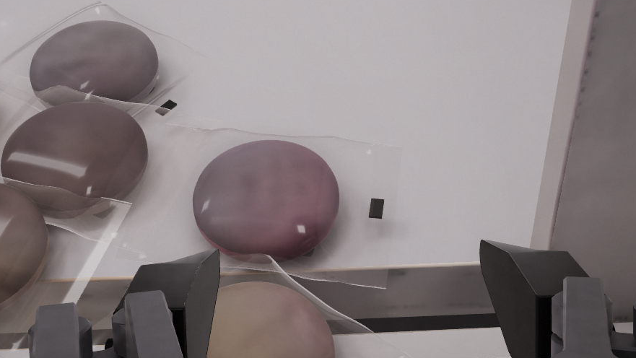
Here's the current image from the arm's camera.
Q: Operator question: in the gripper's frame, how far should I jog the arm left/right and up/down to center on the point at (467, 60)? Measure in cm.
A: right: 4.9; up: 3.2
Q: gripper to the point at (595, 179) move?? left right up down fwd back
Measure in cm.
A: right: 6.2; up: 1.5; forward: 1.5
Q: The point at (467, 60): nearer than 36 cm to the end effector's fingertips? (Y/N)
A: Y
